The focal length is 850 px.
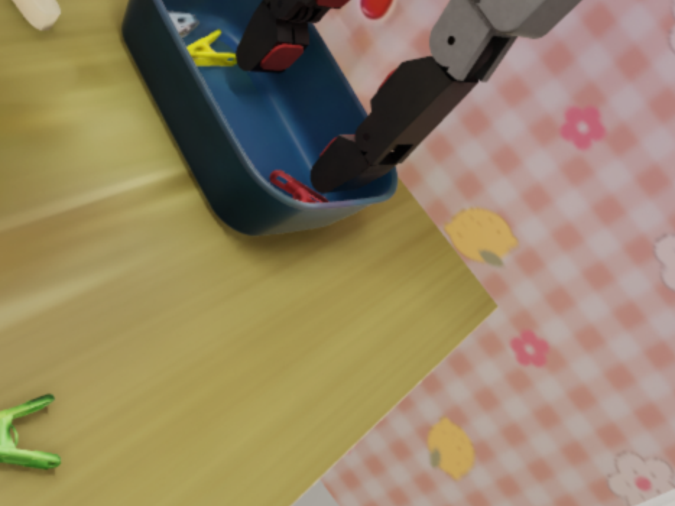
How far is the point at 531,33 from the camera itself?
55.4 cm

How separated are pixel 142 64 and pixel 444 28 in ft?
0.756

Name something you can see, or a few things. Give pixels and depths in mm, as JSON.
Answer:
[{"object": "yellow clothespin", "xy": [204, 48], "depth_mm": 706}, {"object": "green clothespin", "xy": [7, 453], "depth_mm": 415}, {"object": "red clothespin", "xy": [295, 185], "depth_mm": 684}]

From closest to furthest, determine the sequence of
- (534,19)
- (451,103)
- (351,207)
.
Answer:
(534,19), (451,103), (351,207)

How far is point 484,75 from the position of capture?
0.590m

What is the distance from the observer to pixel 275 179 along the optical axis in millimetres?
682

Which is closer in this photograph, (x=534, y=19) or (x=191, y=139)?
(x=534, y=19)

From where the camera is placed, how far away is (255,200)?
1.926 feet

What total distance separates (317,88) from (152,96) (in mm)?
150

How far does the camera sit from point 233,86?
723mm

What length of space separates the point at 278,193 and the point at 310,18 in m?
0.183

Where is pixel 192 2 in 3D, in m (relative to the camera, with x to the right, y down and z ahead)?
(-0.121, -0.209, 0.715)

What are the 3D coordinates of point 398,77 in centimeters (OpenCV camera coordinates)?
(4.2, -12.3, 59.6)

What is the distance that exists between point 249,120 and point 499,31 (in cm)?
24.6

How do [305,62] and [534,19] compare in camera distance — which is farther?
[305,62]

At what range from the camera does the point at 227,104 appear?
0.704 metres

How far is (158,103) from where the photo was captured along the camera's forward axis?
25.14 inches

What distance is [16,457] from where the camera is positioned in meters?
0.420
